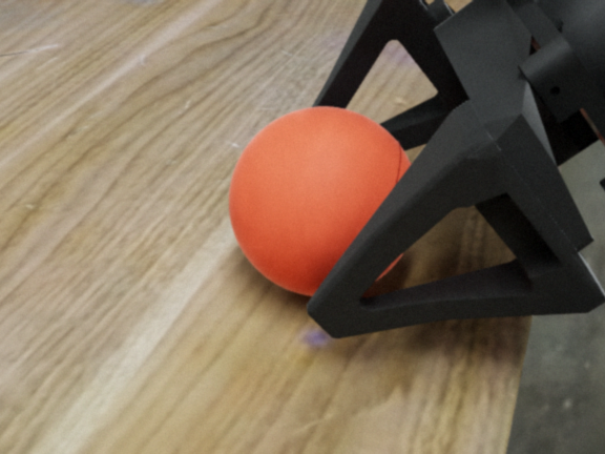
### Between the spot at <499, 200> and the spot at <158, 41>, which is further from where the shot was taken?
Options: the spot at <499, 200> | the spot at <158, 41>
the spot at <158, 41>

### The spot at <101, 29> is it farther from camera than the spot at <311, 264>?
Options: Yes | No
Yes

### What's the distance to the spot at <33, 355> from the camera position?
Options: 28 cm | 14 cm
28 cm

